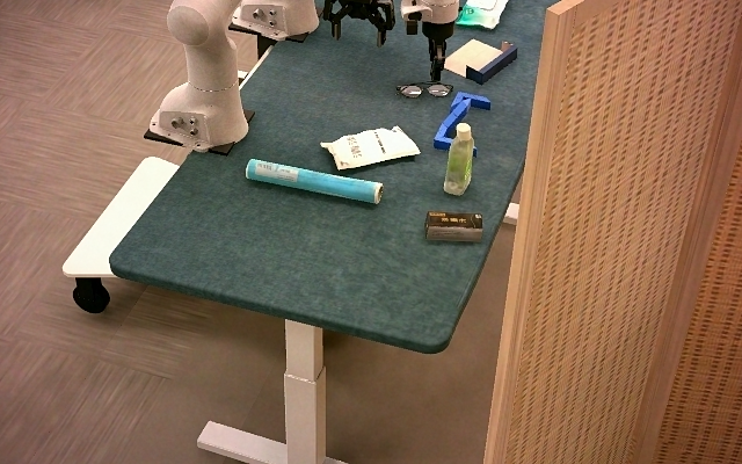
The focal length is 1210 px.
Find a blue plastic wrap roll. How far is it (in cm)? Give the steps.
Pixel: (350, 188)
Opposite edges: (245, 168), (381, 194)
Apparent size = sqrt((381 - 245)**2 + (194 - 168)**2) = 138 px
Physical size ~ 30.3 cm
Distance from the camera = focal length * physical size / apparent size = 1210 * 30.3 / 138 = 265.7 cm
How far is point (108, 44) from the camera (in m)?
4.394
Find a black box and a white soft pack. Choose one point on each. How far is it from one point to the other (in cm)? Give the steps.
Black box: pixel (441, 226), depth ~ 247.8 cm
White soft pack: pixel (351, 147), depth ~ 268.3 cm
Difference across the image ~ 25.7 cm
Depth difference = 268.3 - 247.8 = 20.5 cm
Total distance = sqrt(difference across the image**2 + depth difference**2) = sqrt(25.7**2 + 20.5**2) = 32.9 cm
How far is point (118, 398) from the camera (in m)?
3.127
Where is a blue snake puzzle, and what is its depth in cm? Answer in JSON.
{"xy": [463, 98], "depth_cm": 285.6}
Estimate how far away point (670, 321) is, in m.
2.072
